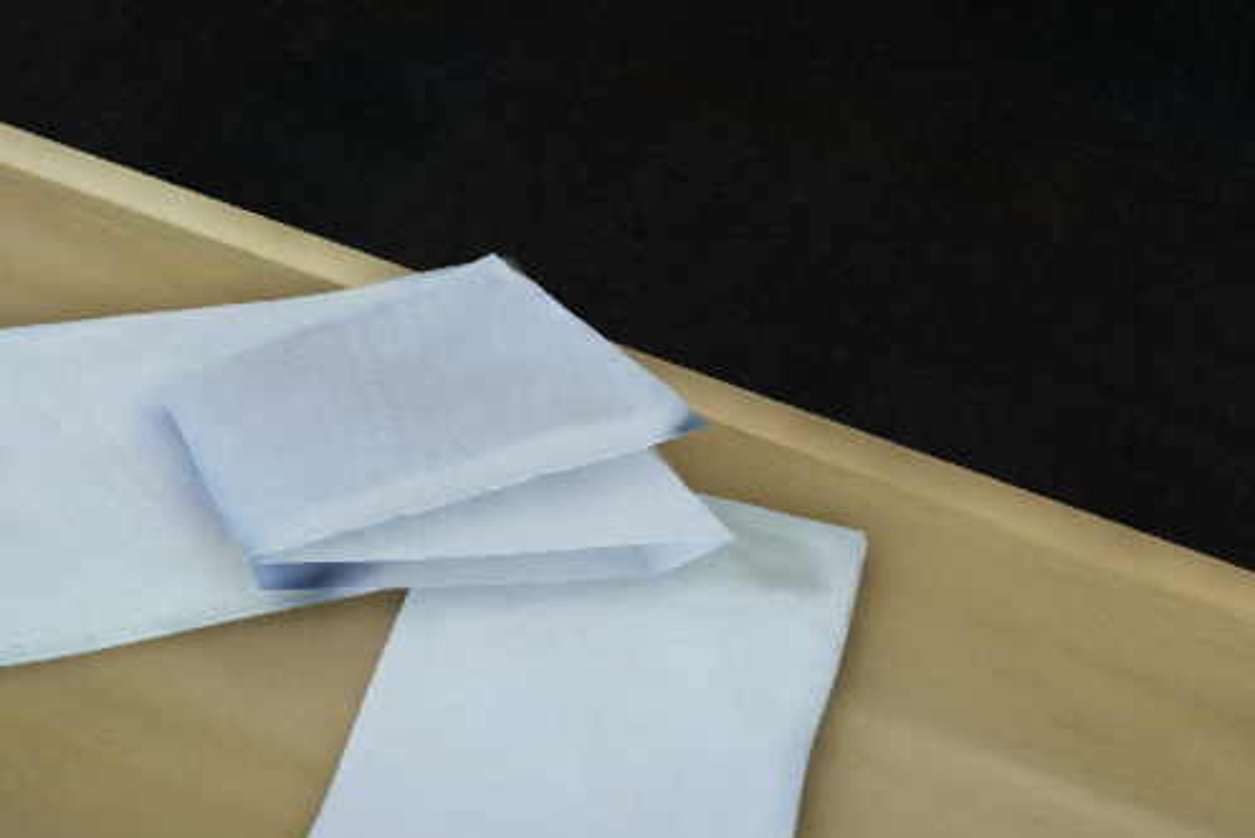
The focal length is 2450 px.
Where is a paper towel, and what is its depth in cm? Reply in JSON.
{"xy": [347, 446], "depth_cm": 63.0}
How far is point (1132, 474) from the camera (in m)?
1.800
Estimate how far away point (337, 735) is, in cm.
60.3
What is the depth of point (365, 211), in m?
1.925
